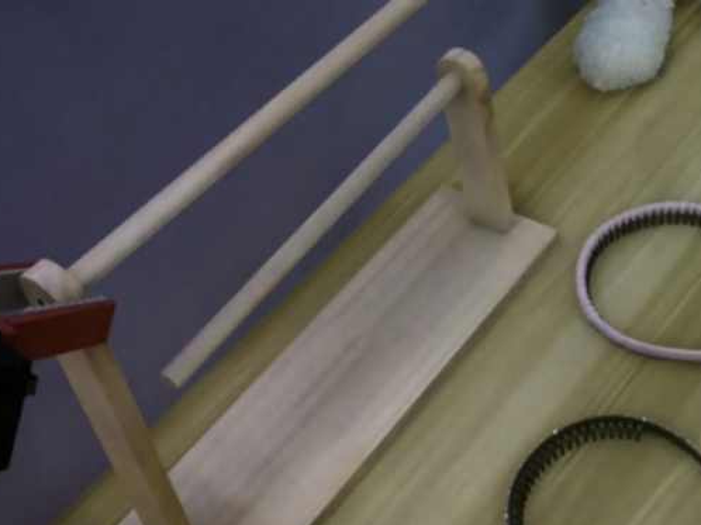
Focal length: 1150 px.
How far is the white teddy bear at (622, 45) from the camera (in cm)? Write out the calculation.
Physical size: about 7.3 cm
Edge pixels: (572, 45), (667, 45)
Size in the image = 667 - 572 = 95 px
Distance from the camera = focal length * physical size / size in the image = 1150 * 7.3 / 95 = 88.4 cm
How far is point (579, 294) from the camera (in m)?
0.75
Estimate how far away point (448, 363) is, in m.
0.73
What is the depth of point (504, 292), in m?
0.76
